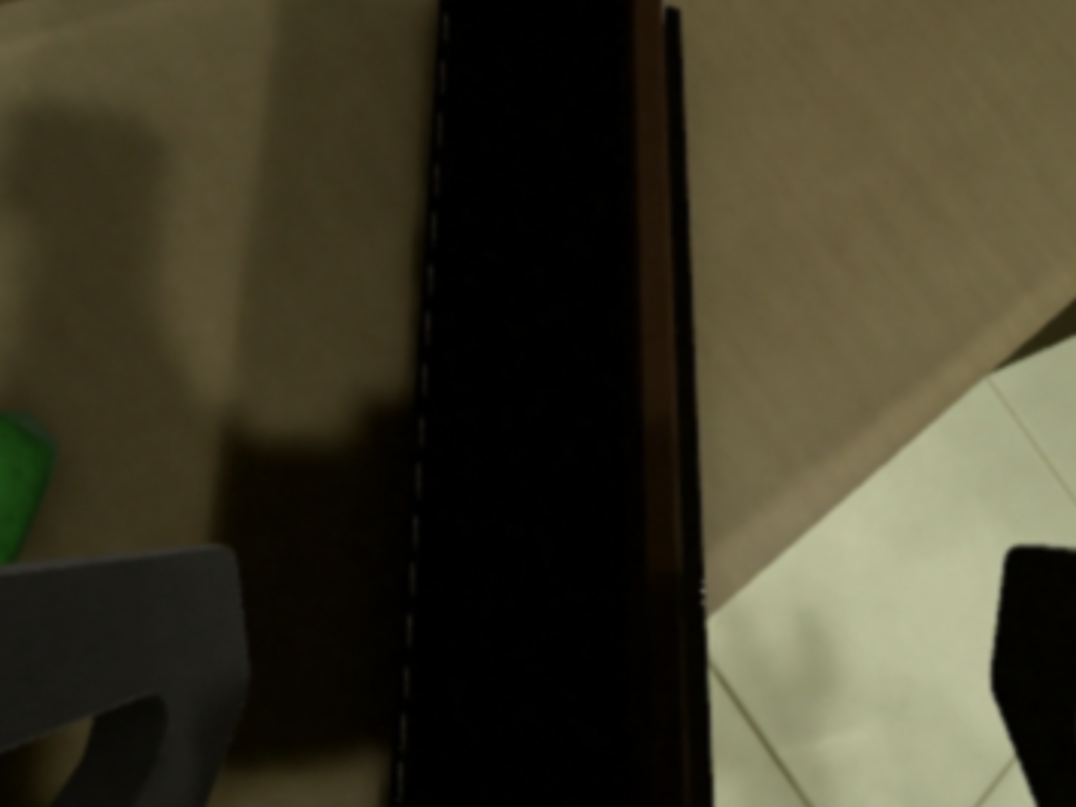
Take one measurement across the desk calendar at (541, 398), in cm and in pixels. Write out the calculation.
Real size ≈ 7.4 cm
Endpoints: (414, 398), (698, 398)
Apparent size = 698 − 414 = 284 px
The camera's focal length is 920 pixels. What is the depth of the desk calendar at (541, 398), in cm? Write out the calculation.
Distance = focal length × real size / apparent size = 920 × 7.4 / 284 = 24.0 cm
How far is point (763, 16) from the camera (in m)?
0.330
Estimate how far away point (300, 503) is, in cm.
21.8
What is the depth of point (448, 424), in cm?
21.5
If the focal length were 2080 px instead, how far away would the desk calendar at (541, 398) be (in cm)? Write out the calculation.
Distance = focal length × real size / apparent size = 2080 × 7.4 / 284 = 54.2 cm
